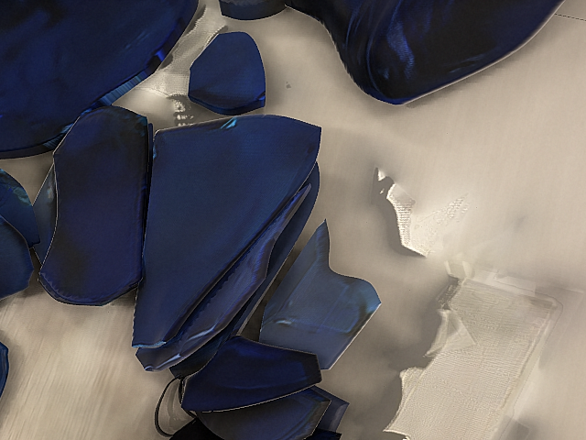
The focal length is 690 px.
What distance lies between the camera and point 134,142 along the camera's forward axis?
0.64m

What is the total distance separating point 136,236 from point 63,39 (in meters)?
0.20

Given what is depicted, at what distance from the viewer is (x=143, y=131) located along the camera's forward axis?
25.31 inches

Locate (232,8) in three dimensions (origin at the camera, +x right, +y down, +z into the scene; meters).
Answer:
(-0.061, -0.213, 0.695)

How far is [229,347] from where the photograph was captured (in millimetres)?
546

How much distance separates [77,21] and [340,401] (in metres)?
0.42

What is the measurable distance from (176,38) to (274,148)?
0.17 m

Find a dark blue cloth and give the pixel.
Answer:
[221,386]

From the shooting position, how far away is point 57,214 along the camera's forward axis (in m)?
0.62

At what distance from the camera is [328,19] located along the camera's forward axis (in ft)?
2.21

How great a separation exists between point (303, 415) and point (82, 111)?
34.3 centimetres

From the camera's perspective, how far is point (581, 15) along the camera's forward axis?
0.71m

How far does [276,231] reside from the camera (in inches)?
22.62

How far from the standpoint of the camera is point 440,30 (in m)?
0.64

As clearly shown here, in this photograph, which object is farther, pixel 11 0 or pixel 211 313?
pixel 11 0

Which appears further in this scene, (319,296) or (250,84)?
(250,84)

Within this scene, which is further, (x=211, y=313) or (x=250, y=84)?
(x=250, y=84)

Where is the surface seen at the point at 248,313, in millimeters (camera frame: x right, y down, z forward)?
(-36, 76, 564)
